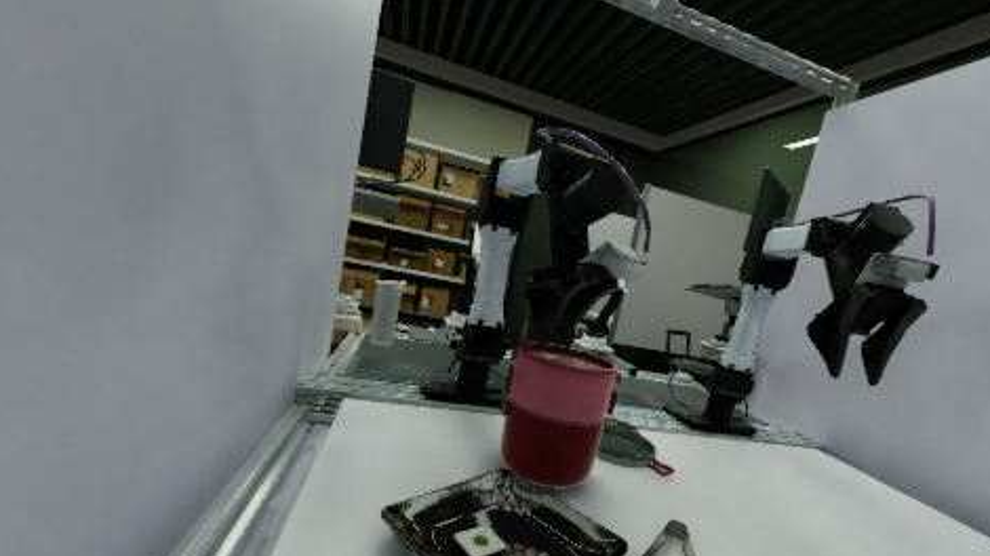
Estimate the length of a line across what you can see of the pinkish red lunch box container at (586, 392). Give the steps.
Physical size: about 16.0 cm
Edges: (508, 378), (616, 401)
Apparent size = sqrt((616 - 508)^2 + (401 - 378)^2) = 110 px
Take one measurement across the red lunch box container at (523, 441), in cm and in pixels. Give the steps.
Physical size: about 13.5 cm
Edges: (501, 439), (596, 455)
Apparent size = sqrt((596 - 501)^2 + (455 - 439)^2) = 96 px
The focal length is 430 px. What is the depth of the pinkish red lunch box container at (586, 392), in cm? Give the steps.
Depth = focal length * physical size / apparent size = 430 * 16.0 / 110 = 62.5 cm
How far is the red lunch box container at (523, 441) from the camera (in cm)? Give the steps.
Depth = focal length * physical size / apparent size = 430 * 13.5 / 96 = 60.5 cm
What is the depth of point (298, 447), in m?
0.617
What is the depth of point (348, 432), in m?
0.639
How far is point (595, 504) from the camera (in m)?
0.584
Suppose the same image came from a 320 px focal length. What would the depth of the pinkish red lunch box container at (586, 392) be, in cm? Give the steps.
Depth = focal length * physical size / apparent size = 320 * 16.0 / 110 = 46.5 cm
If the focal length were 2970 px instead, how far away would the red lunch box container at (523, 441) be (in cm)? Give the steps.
Depth = focal length * physical size / apparent size = 2970 * 13.5 / 96 = 417.7 cm
